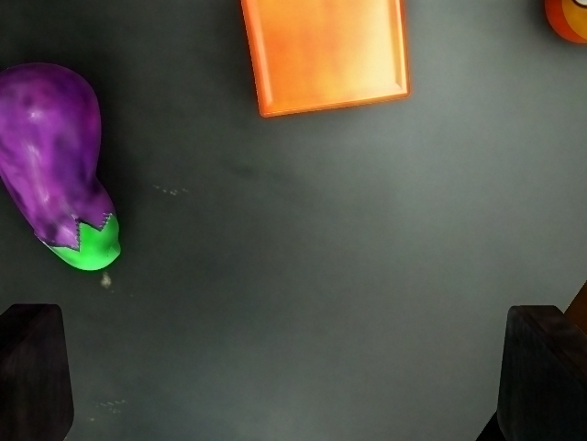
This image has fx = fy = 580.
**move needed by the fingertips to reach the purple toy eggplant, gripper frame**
8.0 cm to the left, then 0.7 cm up, then 10.2 cm forward

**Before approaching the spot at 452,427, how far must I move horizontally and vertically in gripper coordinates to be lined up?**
7.4 cm to the right, then 11.6 cm down

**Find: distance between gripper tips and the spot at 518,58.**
16.8 cm

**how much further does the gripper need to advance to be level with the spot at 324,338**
13.5 cm

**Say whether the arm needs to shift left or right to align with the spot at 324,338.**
right

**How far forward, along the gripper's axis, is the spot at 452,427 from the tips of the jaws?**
13.5 cm

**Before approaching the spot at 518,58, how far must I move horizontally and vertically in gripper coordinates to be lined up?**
8.6 cm to the right, then 4.5 cm up

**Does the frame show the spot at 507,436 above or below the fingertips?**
below

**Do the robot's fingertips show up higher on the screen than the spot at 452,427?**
yes

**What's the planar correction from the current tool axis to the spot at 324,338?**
1.4 cm to the right, then 7.1 cm down

